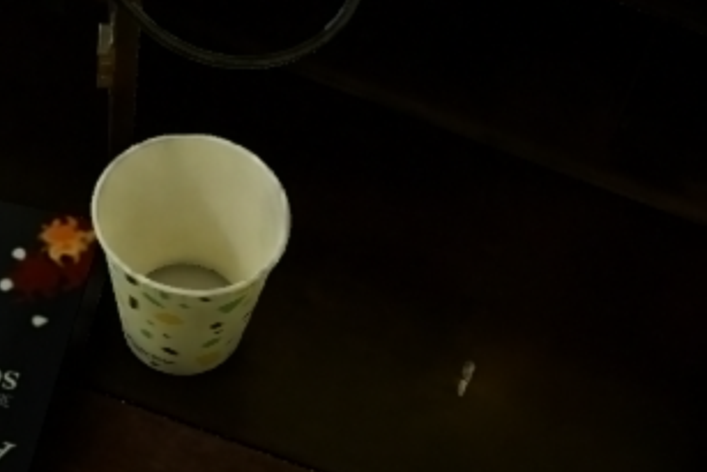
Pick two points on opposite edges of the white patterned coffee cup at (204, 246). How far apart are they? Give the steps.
Physical span ≈ 8.5 cm
Endpoints: (111, 274), (289, 222)
Span in the image = √((289 - 111)² + (274 - 222)²) = 185 px
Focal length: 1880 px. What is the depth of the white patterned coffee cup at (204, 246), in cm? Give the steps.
Distance from the camera = focal length × physical span / span in the image = 1880 × 8.5 / 185 = 86.4 cm
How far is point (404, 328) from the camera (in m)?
0.983
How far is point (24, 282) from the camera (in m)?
0.910
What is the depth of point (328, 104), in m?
1.052
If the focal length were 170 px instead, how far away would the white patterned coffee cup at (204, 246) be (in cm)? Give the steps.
Distance from the camera = focal length × physical span / span in the image = 170 × 8.5 / 185 = 7.8 cm
